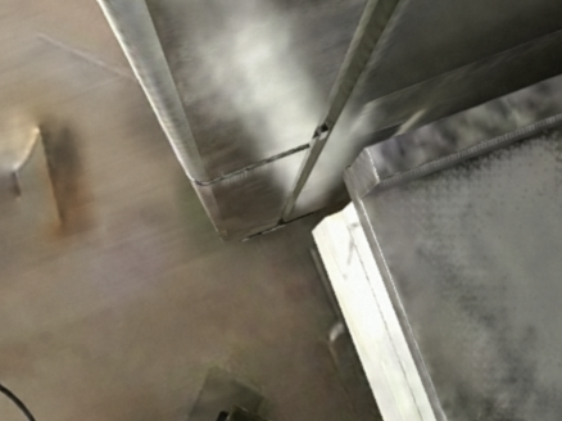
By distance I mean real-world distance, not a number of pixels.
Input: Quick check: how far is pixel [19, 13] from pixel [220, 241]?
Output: 0.45 metres
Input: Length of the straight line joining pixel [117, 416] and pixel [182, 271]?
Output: 0.23 metres
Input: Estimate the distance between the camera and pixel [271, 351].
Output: 1.51 metres
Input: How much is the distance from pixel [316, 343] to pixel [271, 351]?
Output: 0.07 metres
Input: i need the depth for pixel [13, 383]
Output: 1.49 metres
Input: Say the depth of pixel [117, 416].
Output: 1.49 metres
